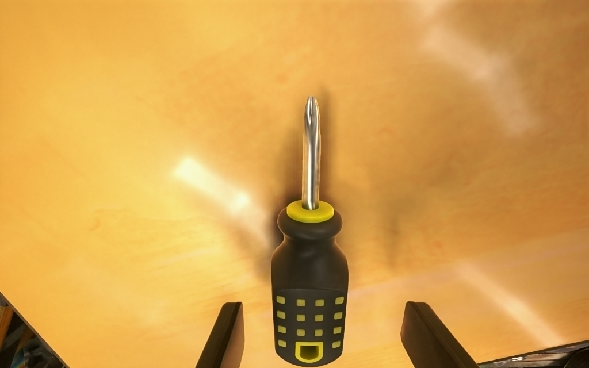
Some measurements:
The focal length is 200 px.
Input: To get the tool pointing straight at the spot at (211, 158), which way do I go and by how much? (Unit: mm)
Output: left: 46 / up: 61
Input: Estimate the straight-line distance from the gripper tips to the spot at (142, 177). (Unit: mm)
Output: 95
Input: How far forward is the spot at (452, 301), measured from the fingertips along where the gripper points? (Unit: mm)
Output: 15
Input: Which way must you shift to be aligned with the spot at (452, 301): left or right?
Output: right
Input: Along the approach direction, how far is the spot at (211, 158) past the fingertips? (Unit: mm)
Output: 13
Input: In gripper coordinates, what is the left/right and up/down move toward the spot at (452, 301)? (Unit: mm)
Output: right: 70 / down: 13
